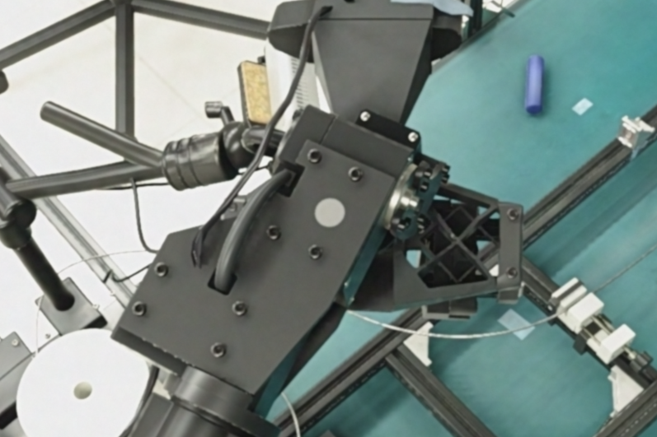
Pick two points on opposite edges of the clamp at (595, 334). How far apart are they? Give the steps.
Real size ≈ 3.8 cm
Edge pixels: (578, 353), (610, 320)
Size in the image = sqrt((610 - 578)^2 + (353 - 320)^2) = 46 px
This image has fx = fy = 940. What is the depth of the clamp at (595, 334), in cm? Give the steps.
Distance from the camera = focal length * real size / size in the image = 940 * 3.8 / 46 = 77.7 cm
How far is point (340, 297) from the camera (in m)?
0.345
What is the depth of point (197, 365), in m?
0.324
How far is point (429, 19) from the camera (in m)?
0.426
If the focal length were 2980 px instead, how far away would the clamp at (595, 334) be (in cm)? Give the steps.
Distance from the camera = focal length * real size / size in the image = 2980 * 3.8 / 46 = 246.2 cm
